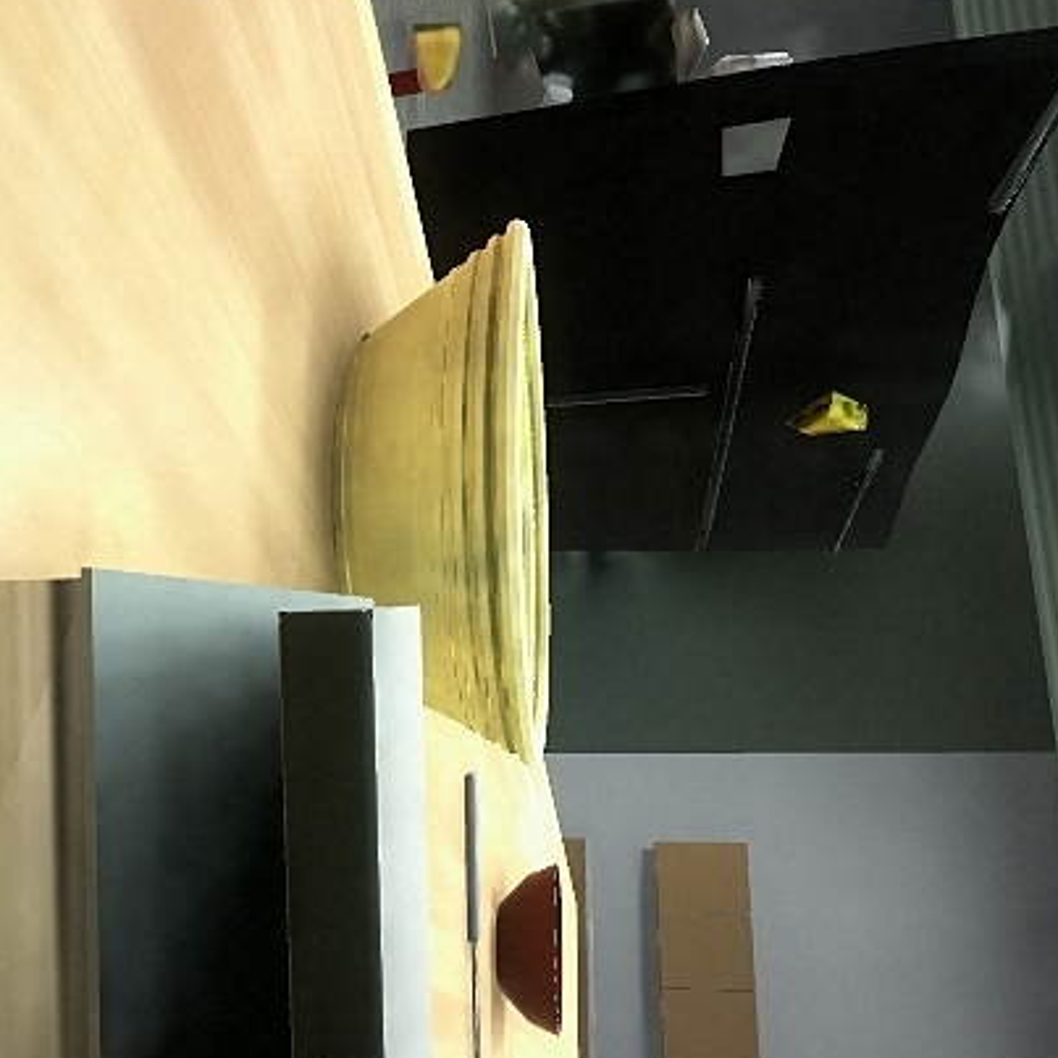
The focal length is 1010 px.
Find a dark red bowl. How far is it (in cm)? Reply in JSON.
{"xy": [521, 975], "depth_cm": 79.2}
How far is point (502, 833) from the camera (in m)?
0.91
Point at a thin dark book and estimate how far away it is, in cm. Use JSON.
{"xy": [353, 920], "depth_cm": 10.6}
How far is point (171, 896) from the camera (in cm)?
13.2
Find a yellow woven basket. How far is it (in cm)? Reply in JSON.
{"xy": [468, 523], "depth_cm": 31.8}
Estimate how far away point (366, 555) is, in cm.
34.4
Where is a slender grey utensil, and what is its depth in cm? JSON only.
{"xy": [468, 836], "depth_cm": 65.9}
